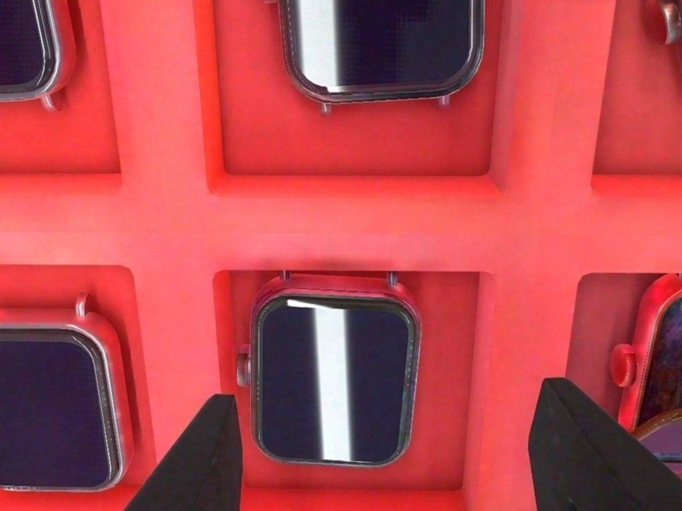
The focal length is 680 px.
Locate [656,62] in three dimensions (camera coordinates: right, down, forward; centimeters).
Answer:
(6.0, -3.7, 13.0)

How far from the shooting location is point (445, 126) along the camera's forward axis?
13.5cm

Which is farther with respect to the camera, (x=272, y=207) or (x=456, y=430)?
(x=456, y=430)

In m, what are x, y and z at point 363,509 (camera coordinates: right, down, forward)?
(0.006, 0.061, 0.163)

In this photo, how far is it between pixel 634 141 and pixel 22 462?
0.485ft

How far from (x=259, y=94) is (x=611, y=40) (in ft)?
0.223

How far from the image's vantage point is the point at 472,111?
134 mm

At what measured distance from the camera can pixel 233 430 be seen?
0.089 metres

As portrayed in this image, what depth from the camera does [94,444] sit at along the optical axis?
0.490 ft

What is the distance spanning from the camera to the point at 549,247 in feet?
0.423

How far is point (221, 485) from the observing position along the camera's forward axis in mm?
80

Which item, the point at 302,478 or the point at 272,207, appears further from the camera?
the point at 302,478

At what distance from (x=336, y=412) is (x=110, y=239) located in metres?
0.059

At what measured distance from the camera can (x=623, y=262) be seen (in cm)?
13.0

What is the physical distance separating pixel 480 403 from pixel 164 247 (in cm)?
7.4

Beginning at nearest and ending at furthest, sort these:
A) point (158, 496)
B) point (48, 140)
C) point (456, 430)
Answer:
point (158, 496)
point (48, 140)
point (456, 430)

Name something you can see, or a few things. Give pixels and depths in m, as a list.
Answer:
- smartwatch (358, 399): 0.144 m

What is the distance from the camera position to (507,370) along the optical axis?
0.139 m
